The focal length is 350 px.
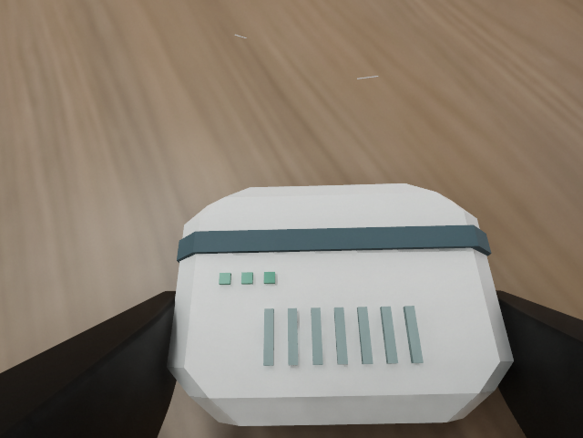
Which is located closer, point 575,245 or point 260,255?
point 260,255

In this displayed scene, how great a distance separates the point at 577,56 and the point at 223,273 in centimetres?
19.5

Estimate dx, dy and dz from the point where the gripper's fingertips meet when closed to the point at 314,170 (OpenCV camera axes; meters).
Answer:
(0.002, -0.039, 0.056)

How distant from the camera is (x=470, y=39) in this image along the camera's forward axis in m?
0.167

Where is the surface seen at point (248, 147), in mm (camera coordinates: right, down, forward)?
(-17, -28, 136)

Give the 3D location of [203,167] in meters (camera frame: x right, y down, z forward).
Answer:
(-0.033, -0.019, 0.131)

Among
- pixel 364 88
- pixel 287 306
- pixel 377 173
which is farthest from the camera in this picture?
pixel 364 88

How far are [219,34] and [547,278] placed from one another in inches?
6.62

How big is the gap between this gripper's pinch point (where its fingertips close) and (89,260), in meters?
0.082

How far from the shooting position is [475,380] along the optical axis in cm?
5.6

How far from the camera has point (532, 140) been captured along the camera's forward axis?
0.138 meters

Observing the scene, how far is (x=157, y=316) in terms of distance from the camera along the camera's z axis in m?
0.058

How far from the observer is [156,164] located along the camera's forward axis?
0.131 m

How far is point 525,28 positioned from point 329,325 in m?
0.191

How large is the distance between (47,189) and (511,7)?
0.229 metres

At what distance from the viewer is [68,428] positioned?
1.52 inches

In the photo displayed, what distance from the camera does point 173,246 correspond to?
11.6cm

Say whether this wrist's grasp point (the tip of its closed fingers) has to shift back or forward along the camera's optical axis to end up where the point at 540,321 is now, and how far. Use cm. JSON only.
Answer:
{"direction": "back", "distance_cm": 1.9}

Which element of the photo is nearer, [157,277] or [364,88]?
[157,277]

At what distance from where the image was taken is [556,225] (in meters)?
0.120

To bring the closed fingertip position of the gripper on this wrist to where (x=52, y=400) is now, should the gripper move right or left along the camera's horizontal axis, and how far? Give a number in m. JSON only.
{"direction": "left", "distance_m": 0.031}

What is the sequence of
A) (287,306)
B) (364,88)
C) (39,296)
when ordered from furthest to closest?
(364,88) → (39,296) → (287,306)

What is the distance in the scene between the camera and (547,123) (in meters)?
0.142

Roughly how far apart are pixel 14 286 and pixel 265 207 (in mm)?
94

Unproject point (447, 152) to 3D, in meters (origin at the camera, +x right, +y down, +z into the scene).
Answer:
(0.060, -0.026, 0.135)

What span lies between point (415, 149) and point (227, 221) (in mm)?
95
